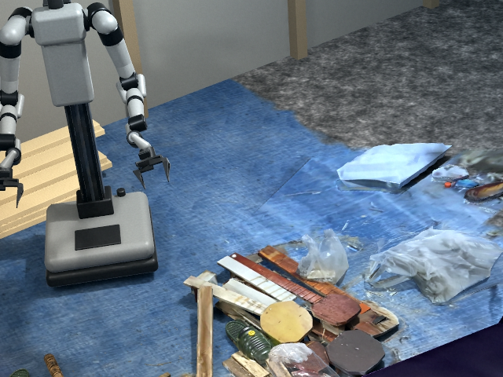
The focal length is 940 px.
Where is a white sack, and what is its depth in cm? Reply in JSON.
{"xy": [382, 170], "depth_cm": 462.0}
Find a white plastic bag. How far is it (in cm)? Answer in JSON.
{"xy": [429, 253], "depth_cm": 399.3}
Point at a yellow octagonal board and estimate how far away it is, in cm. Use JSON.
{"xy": [288, 326], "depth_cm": 370.1}
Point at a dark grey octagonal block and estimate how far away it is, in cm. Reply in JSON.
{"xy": [351, 350], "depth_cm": 361.8}
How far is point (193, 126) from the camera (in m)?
5.372
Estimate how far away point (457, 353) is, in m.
2.758
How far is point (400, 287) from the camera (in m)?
4.011
